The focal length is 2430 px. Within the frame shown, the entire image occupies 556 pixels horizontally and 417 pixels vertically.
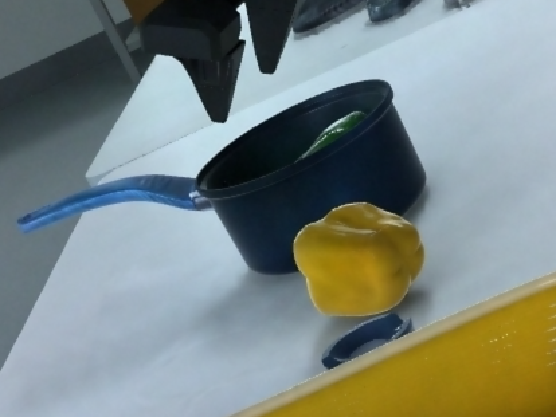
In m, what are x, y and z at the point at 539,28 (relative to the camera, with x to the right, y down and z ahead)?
(0.235, -0.162, 2.194)

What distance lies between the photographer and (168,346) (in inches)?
73.59

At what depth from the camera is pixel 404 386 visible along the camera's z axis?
1.415m

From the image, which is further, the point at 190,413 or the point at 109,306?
the point at 109,306

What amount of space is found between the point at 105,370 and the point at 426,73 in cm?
51.0

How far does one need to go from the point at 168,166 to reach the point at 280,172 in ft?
1.850

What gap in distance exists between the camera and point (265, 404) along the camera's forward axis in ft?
4.698

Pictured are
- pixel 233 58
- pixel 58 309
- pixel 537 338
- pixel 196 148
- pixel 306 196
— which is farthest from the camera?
pixel 196 148

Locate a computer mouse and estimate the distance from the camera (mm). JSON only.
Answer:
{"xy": [325, 10], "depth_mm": 2628}

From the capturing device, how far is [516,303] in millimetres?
1405

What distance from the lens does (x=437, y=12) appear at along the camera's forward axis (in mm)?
2440

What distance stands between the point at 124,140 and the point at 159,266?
20.78 inches

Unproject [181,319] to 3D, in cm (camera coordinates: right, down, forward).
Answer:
(-7.6, 8.8, 191.5)

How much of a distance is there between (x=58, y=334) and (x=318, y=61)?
56.9 cm

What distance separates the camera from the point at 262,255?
6.179 feet

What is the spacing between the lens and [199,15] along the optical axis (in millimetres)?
1639

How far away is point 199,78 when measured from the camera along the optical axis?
169.8cm

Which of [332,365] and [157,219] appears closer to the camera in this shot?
[332,365]

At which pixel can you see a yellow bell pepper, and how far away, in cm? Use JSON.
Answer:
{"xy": [357, 247], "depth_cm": 168.3}

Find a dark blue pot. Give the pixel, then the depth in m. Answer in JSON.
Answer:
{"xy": [267, 225], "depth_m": 1.862}
